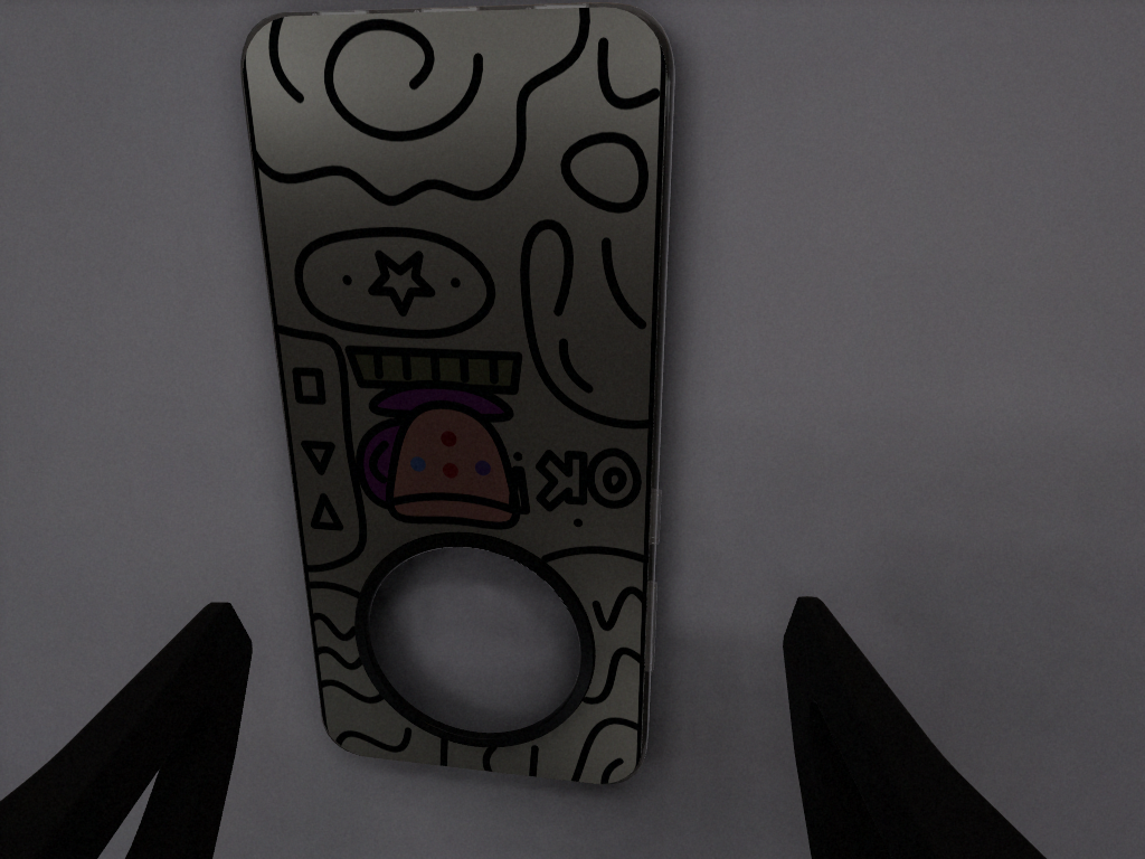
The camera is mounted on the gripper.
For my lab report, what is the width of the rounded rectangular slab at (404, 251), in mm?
I'd put it at 79 millimeters.
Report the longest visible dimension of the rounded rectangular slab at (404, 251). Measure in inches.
Estimated 6.4 inches.
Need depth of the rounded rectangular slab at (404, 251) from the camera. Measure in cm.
14.8 centimeters or so.
